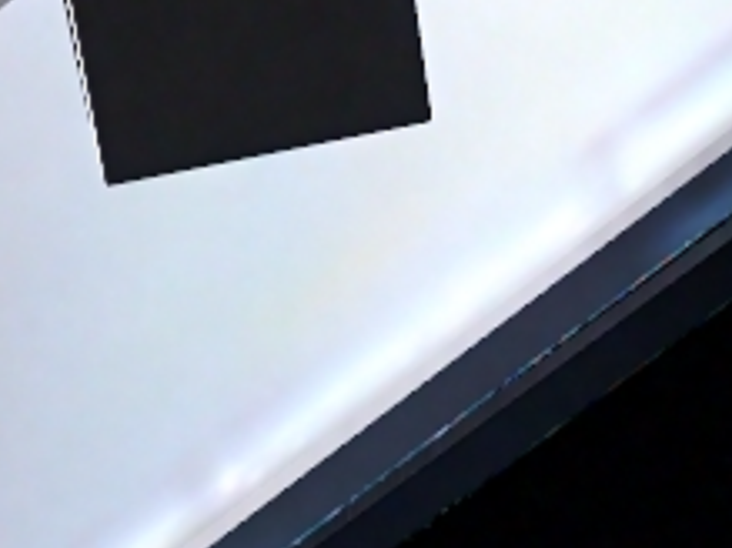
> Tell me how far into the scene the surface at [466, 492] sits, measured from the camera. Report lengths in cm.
45.7cm
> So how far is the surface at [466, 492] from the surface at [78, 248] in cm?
7.8cm
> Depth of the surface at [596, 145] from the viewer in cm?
45.6cm
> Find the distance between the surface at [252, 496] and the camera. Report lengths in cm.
45.2cm
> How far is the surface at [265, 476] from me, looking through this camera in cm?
45.3cm
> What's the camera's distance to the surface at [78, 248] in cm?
51.4cm
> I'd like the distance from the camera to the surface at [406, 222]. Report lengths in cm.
47.0cm
